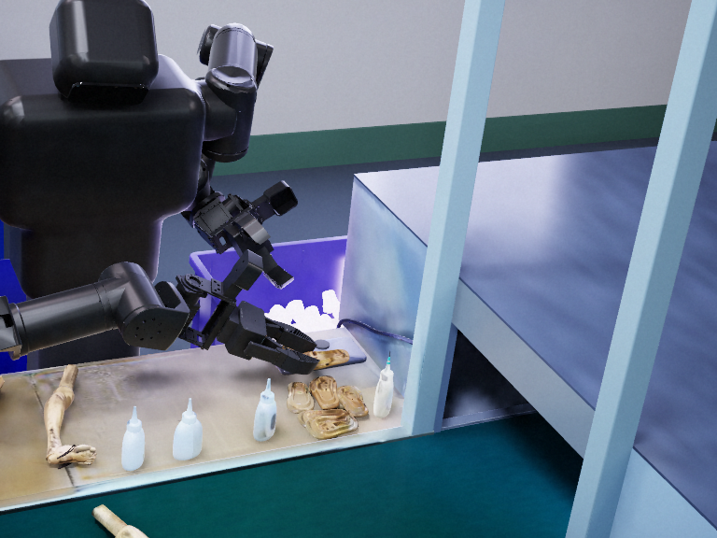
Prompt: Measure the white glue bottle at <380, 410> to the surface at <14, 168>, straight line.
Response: 2.2 feet.

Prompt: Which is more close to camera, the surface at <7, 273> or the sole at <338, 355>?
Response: The sole at <338, 355>.

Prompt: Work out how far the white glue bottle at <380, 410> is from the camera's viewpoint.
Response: 6.9 feet.

